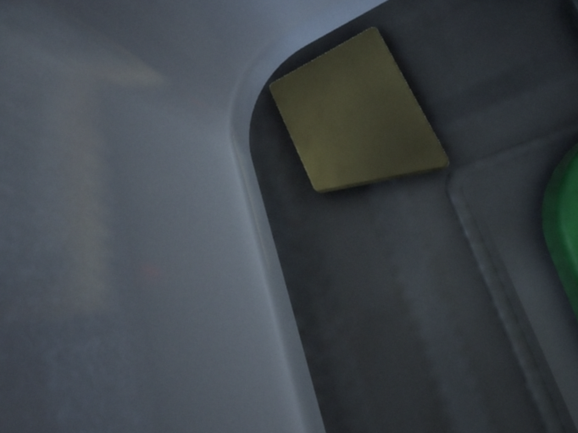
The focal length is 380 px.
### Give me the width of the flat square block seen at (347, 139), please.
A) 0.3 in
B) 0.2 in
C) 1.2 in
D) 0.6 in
C

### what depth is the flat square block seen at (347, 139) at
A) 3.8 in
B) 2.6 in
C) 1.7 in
A

